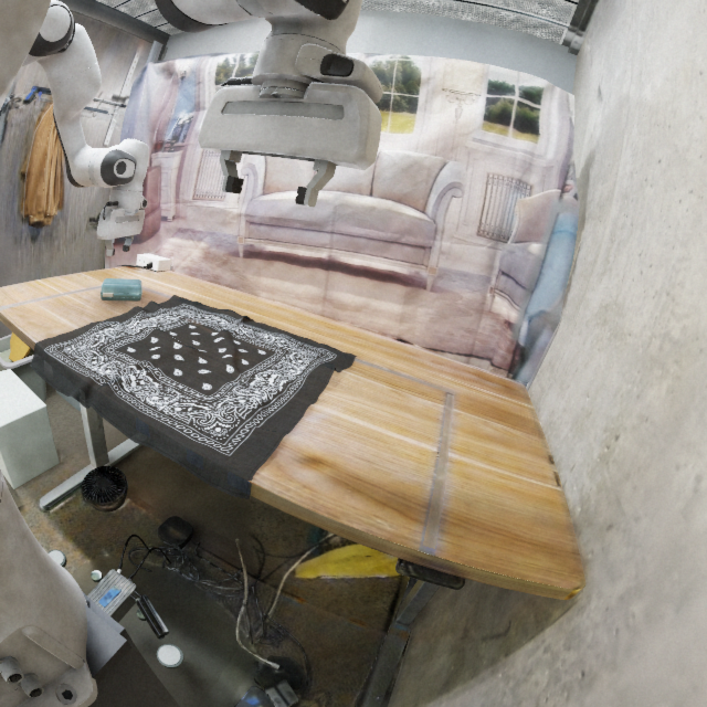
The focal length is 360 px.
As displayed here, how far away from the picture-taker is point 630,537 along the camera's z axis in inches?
10.80

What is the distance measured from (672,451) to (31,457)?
188.3 cm

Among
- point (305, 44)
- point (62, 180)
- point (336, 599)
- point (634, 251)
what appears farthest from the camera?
point (62, 180)

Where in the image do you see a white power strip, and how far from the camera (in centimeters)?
(151, 260), 117.4 centimeters

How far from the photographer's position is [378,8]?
4.142ft

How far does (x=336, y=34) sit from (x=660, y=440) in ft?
1.805

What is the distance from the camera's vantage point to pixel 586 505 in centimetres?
40.5

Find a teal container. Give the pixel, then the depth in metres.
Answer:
(125, 288), 0.811 metres

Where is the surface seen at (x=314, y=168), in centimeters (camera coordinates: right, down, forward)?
(-3.6, -17.2, 29.9)

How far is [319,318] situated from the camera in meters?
1.082

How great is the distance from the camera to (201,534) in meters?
1.166

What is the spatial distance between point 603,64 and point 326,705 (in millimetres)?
2174

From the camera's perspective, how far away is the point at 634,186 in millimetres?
498

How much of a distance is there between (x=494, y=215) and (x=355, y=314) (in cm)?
50.5

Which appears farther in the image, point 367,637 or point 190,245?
point 190,245

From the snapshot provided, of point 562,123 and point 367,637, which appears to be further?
point 367,637

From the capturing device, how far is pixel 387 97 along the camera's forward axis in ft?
2.755

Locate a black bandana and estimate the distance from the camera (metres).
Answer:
(212,362), 0.635 metres

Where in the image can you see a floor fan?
(99, 485)

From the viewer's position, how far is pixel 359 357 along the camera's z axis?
855 millimetres

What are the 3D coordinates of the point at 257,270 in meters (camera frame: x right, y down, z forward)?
(-0.314, -0.274, 1.121)
